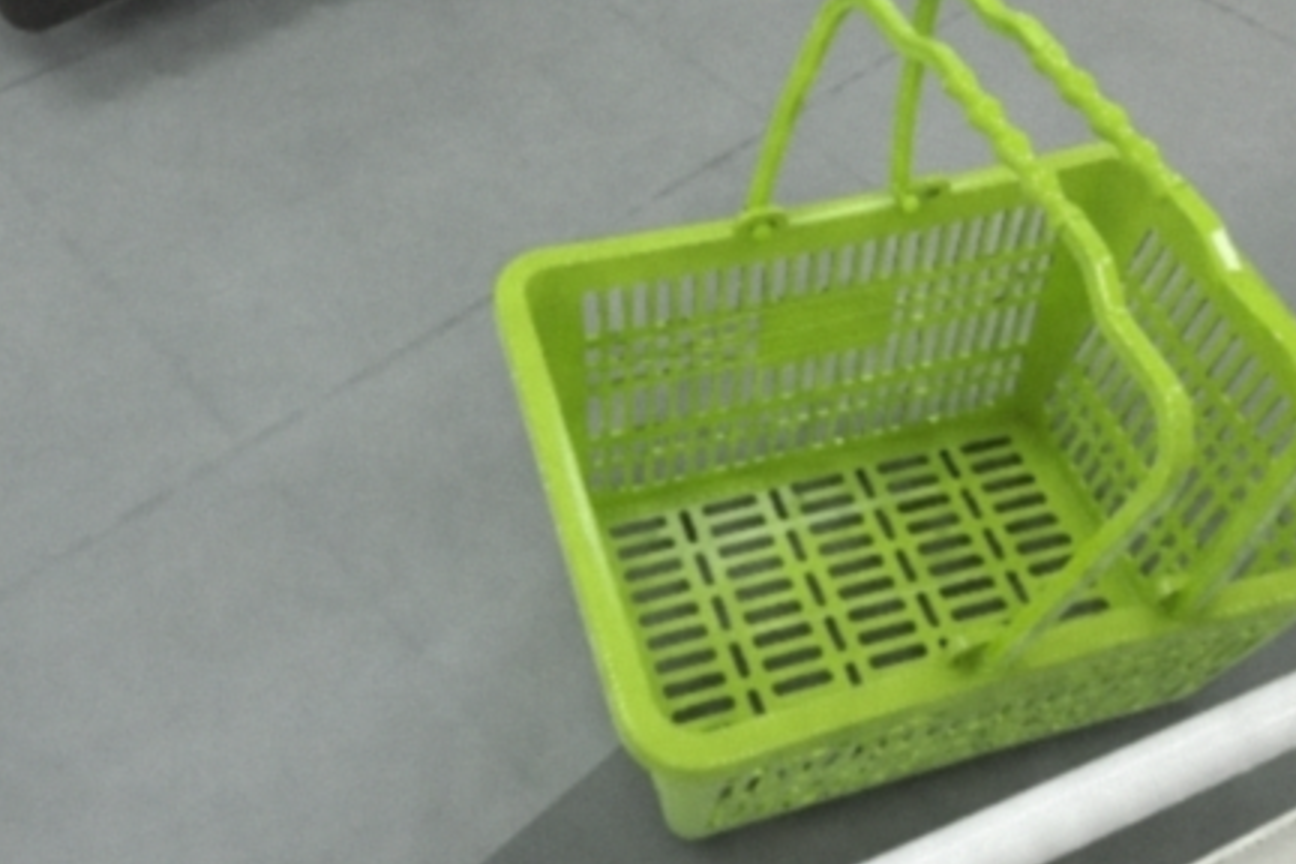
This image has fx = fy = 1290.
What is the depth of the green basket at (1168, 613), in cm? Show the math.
Physical size ≈ 25.9 cm
Edge pixels: (564, 559), (1229, 239)
Size in the image = √((1229 - 564)² + (559 - 239)²) = 738 px
Depth = focal length × physical size / size in the image = 1290 × 25.9 / 738 = 45.3 cm
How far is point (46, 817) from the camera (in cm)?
60.3
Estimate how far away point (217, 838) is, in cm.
59.9
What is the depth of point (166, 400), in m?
0.765
